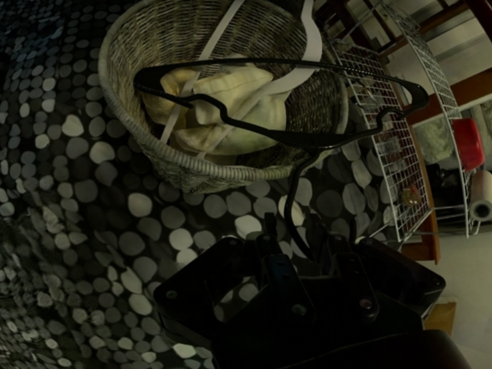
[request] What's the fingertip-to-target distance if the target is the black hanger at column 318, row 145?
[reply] about 7.7 cm
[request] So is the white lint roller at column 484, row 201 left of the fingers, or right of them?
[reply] right
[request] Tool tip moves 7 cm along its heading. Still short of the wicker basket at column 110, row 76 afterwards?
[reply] no
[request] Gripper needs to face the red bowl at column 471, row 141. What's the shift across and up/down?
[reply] right 38.5 cm / up 7.4 cm
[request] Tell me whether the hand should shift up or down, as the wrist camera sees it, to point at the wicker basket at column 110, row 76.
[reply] up
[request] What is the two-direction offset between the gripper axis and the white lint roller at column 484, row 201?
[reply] right 42.1 cm / down 3.3 cm
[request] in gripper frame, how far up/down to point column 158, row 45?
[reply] up 19.1 cm
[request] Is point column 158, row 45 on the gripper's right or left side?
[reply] left
